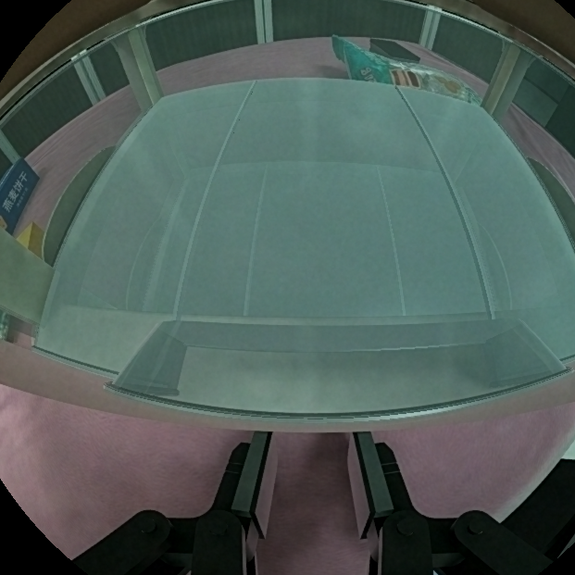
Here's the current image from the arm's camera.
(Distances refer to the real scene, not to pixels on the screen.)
Q: how far away is pixel (381,456) from pixel (153,518)
A rough figure will do. Tell me briefly.
A: Best guess: 7 cm.
Q: Can you see whether pixel (23,288) or pixel (271,481) is farther from the camera? Tell me briefly.
A: It would be pixel (271,481).
Q: Let me know the depth of pixel (238,488). A rough figure will do. Tell me briefly.
A: 6 cm from the camera.
Q: What's the depth of pixel (153,518) in this frame? A rough figure will do. Tell me briefly.
A: The camera is 4 cm from pixel (153,518).
Q: What's the 3D distance pixel (238,488) to pixel (23,288)? A rough figure will do. Tell me briefly.
A: Just about 9 cm.
Q: Tell me the distance from the viewpoint to pixel (237,460). A rough figure will do. Tell me briefly.
A: Somewhere near 7 cm.
Q: Depth estimate for pixel (229,498), please. A rough figure will do. Tell me briefly.
A: That's 6 cm.
Q: how far away is pixel (381,456) from the camera in this shot
A rough figure will do. Tell me briefly.
A: Estimated at 7 cm.
